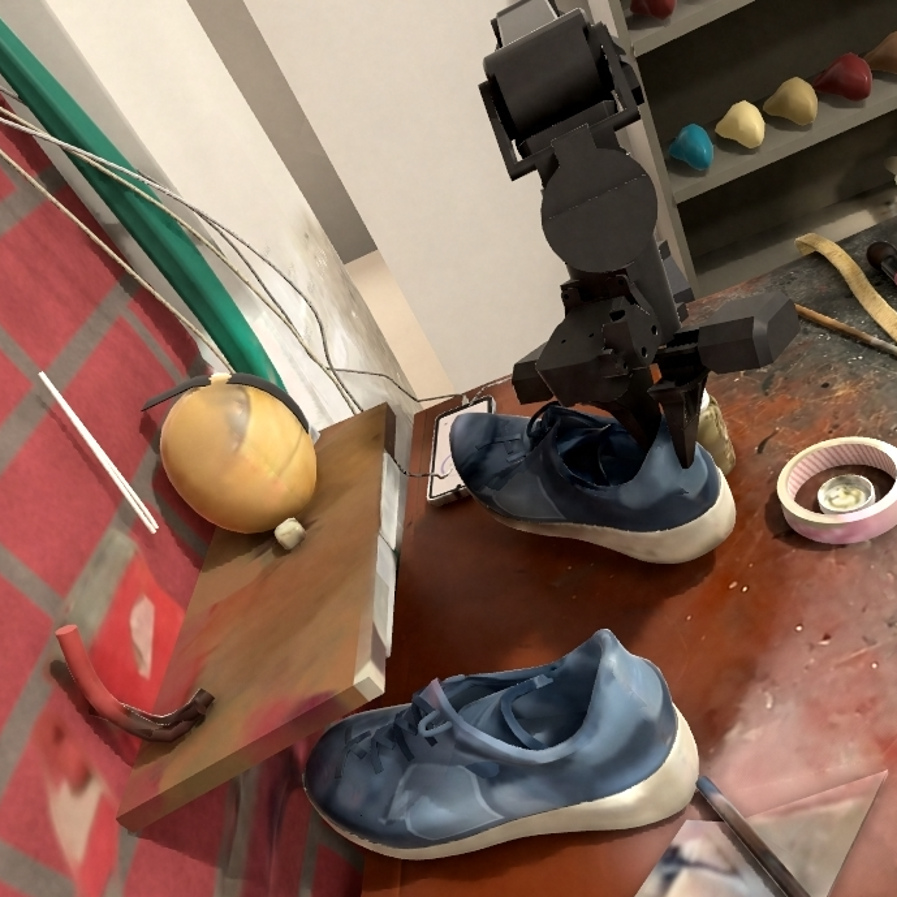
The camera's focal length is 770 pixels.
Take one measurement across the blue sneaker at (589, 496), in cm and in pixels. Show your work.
Physical size ≈ 10.6 cm
Edge pixels: (585, 541), (599, 415)
Size in the image = √((599 - 585)² + (541 - 415)²) = 127 px
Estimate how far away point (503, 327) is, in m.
2.158
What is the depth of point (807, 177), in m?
1.950
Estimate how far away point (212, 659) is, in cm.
48.7
